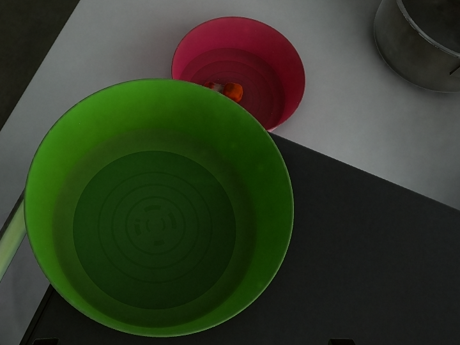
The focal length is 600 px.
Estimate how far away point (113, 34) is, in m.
0.595
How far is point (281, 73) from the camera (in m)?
0.577
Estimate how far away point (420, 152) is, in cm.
57.3
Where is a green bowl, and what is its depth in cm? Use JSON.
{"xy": [237, 248], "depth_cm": 30.9}
